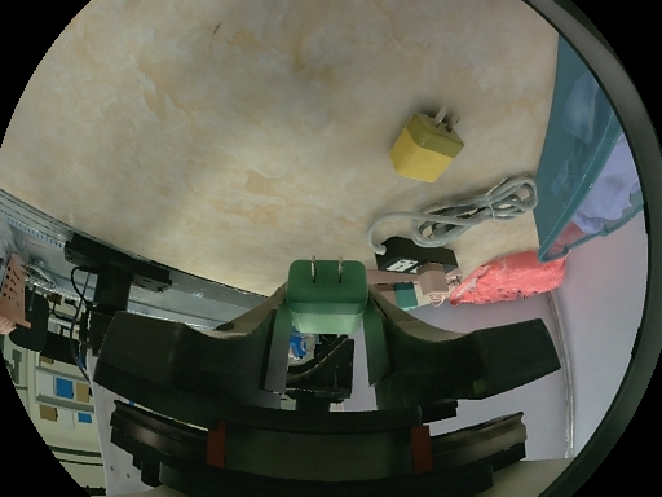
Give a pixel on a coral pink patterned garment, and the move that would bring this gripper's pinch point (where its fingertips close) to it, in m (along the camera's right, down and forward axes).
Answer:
(493, 275), offset (0.398, 0.045, 0.342)

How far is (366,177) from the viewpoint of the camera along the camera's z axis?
0.681 ft

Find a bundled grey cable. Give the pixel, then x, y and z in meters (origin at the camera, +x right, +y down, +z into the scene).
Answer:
(525, 206), at (0.224, -0.048, 0.208)

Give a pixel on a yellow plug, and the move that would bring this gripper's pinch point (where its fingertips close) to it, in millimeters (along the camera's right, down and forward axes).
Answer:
(435, 140), offset (72, -92, -5)

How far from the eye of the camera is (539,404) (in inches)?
18.98

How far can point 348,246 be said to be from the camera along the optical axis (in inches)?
12.80

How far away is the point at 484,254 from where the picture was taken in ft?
1.387

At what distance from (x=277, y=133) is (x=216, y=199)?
9.6 centimetres

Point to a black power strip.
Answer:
(407,262)

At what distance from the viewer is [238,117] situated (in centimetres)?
13.6

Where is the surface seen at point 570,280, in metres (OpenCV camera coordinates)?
(0.718, 0.095, 0.449)

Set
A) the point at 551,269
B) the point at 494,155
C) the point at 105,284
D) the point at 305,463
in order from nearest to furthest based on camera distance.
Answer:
the point at 305,463 < the point at 494,155 < the point at 105,284 < the point at 551,269

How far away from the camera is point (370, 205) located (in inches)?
9.66

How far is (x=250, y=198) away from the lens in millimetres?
214

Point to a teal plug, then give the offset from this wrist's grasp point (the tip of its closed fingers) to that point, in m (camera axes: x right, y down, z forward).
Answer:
[410,300], offset (0.141, 0.072, 0.249)

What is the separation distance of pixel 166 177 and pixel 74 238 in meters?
0.227

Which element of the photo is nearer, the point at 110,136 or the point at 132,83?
the point at 132,83

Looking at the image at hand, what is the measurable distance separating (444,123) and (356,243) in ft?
0.654

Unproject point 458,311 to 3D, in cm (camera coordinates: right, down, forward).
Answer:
(48.6, 24.0, 80.0)

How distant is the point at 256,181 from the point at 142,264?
0.267 meters

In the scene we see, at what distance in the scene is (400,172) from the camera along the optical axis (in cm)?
16.7

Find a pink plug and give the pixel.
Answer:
[435,286]
